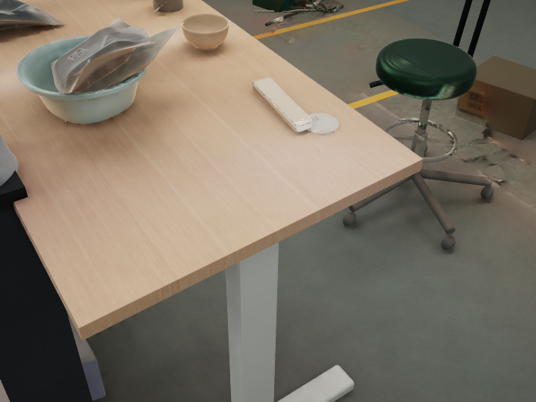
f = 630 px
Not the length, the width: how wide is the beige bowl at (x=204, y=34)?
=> 0.09 meters.
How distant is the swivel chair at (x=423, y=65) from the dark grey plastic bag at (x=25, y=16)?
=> 1.03 meters.
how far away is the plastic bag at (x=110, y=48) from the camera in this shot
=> 0.98 meters.
